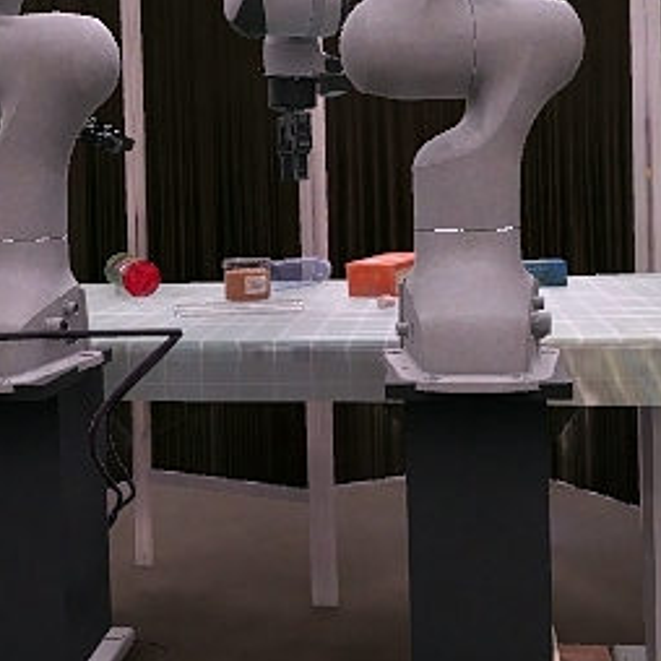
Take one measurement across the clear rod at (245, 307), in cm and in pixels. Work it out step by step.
Real size ≈ 19.5 cm
Edges: (174, 311), (304, 305)
Size in the image = √((304 − 174)² + (311 − 305)²) = 130 px
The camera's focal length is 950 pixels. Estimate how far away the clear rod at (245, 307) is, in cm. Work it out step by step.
Depth = focal length × real size ÷ size in the image = 950 × 19.5 ÷ 130 = 142.5 cm
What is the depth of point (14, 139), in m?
1.01
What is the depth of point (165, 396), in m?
1.23
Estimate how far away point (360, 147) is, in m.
2.12
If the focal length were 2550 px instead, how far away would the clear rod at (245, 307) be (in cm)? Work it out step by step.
Depth = focal length × real size ÷ size in the image = 2550 × 19.5 ÷ 130 = 382.5 cm
